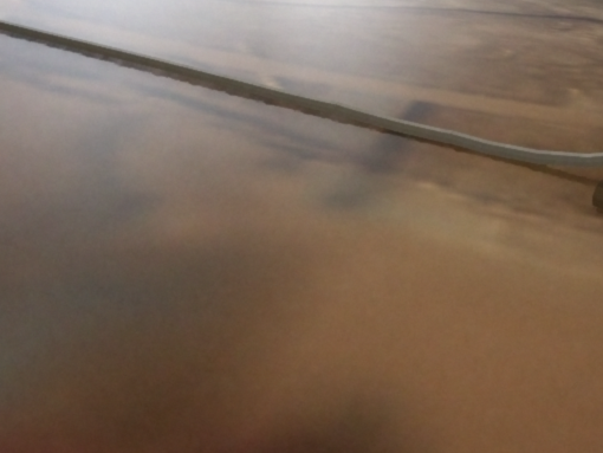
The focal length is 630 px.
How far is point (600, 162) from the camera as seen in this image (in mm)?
188

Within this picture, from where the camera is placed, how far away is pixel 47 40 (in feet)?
1.020

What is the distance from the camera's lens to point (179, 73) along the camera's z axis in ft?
0.893

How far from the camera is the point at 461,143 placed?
21.2cm
